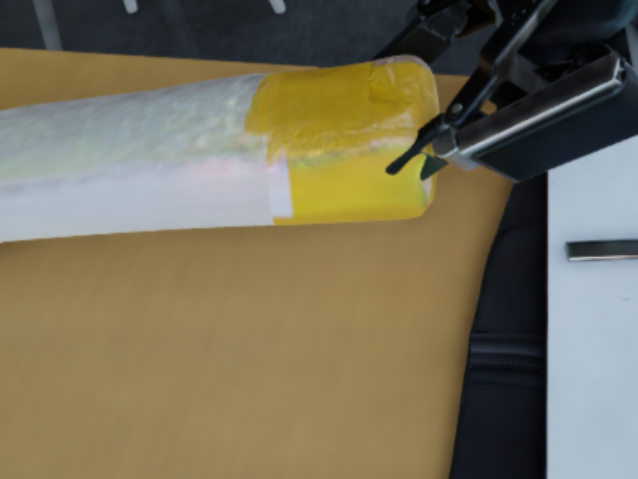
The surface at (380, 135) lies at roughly 26.4 cm from the camera.
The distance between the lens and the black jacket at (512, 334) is 31.5 cm.
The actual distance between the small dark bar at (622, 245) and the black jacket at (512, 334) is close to 6.8 cm.
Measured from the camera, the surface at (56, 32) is 137.0 cm away.
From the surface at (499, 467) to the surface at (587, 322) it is 7.9 cm.
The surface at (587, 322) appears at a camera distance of 30.2 cm.
